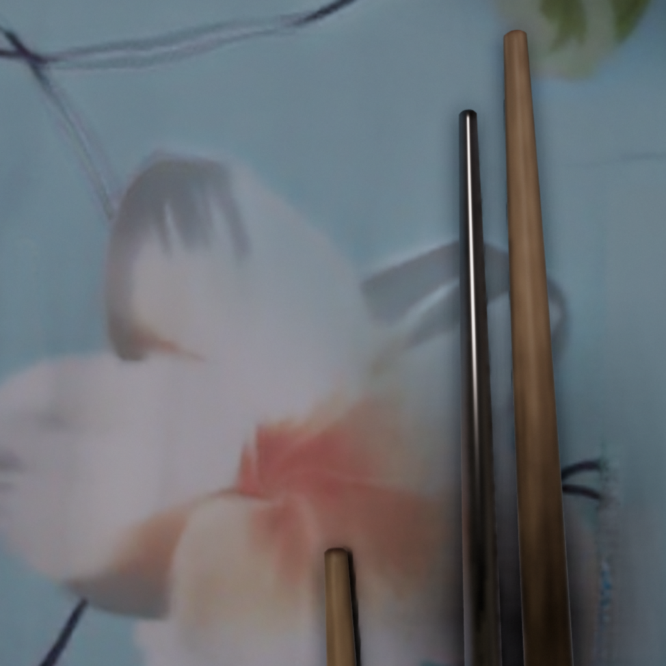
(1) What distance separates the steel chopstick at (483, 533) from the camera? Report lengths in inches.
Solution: about 4.7 in
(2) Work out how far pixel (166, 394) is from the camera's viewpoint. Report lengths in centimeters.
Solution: about 12.7 cm
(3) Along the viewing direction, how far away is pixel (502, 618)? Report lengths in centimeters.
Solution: about 12.4 cm
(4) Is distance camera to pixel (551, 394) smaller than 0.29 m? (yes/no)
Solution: yes
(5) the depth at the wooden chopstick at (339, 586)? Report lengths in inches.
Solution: about 4.7 in
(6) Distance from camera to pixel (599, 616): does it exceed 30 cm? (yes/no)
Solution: no
